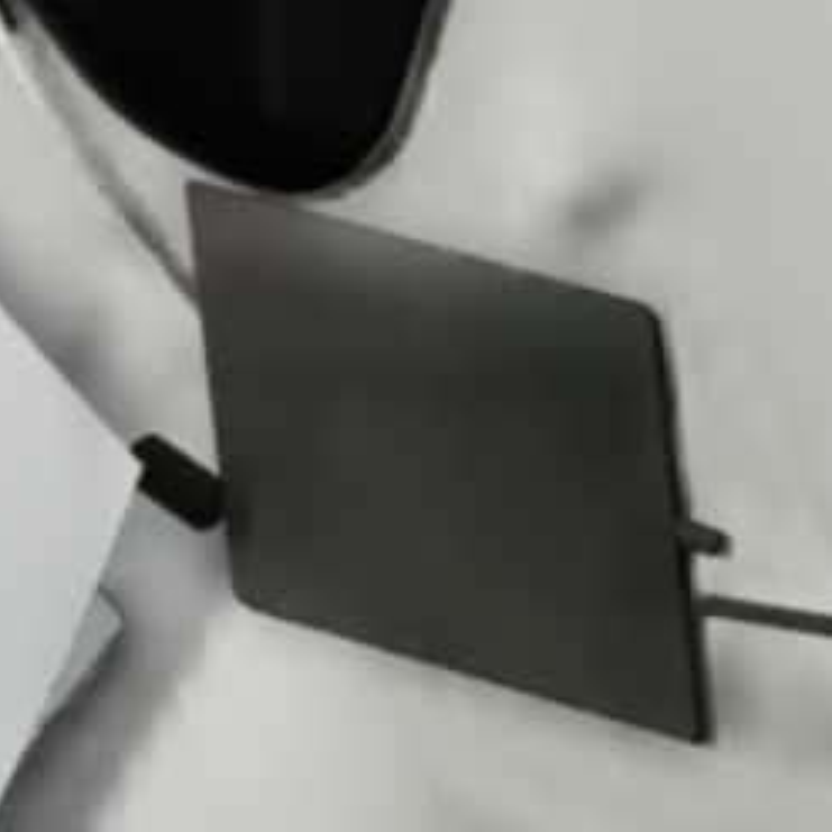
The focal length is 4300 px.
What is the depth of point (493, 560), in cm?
93.1
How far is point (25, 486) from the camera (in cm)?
94.0
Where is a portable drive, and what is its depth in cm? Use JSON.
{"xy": [392, 402], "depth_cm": 95.2}
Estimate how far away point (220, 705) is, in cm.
95.2
